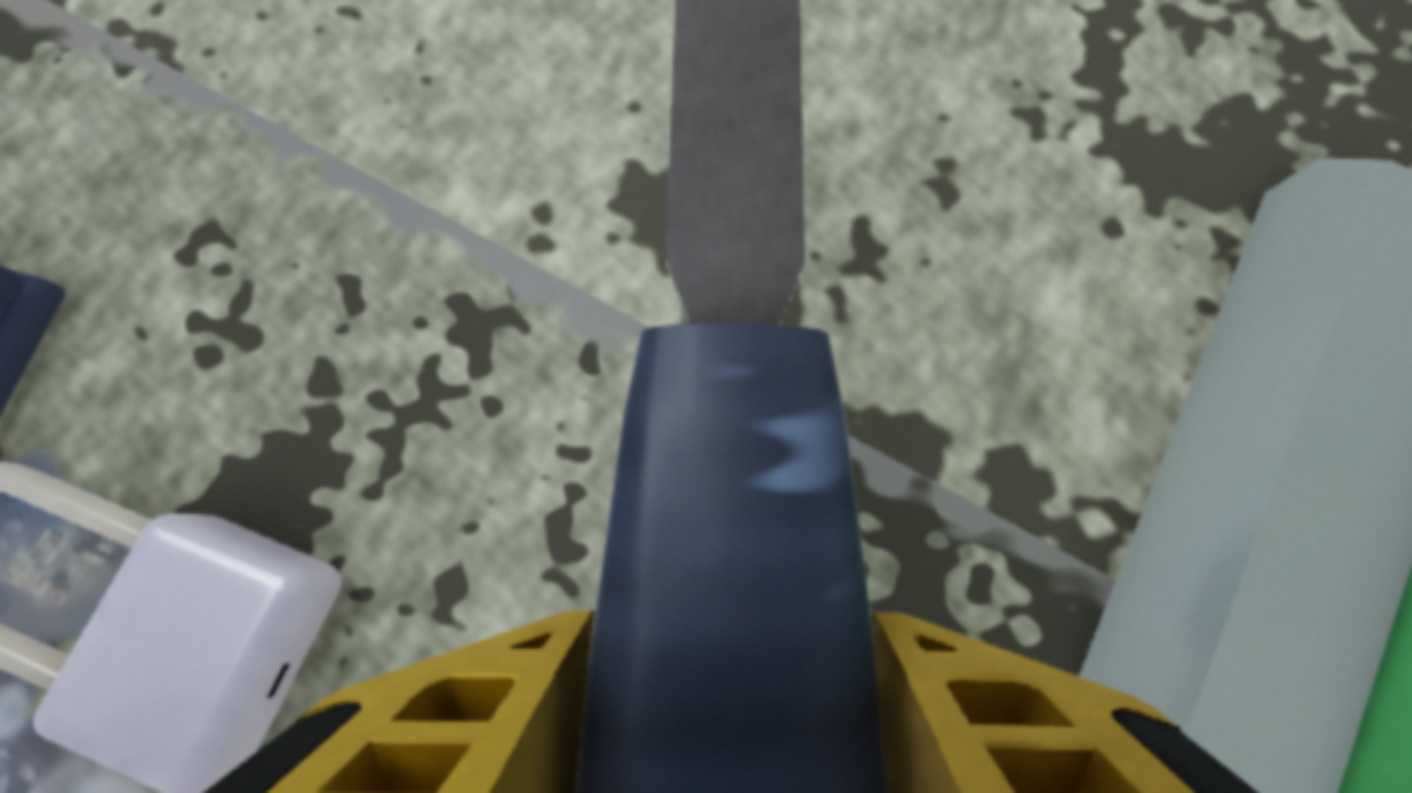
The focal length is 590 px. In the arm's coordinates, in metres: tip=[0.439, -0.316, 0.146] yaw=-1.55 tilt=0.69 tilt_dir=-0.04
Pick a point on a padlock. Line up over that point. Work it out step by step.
Padlock: pixel (185, 647)
Going straight down, the gripper lands at: (723, 593)
Gap right in the image ≈ -0.130 m
Gap up in the image ≈ -0.012 m
Image right, in the arm's axes = (cos(yaw), sin(yaw)) = (cos(-1.55), sin(-1.55)) = (0.021, -1.000)
Image up, in the arm's axes = (-sin(yaw), cos(yaw)) = (1.000, 0.021)
Move = gap right × image right + gap up × image up = -0.130 × (0.021, -1.000) + (-0.012) × (1.000, 0.021) = (-0.015, 0.130) m
New position = tip + move = (0.439, -0.316) + (-0.015, 0.130) = (0.424, -0.186) m
Length of the move = √((-0.015)² + 0.130²) = 0.131 m
Lined up to begin with (within 0.02 m)? 0.131 ≥ 0.02, so no
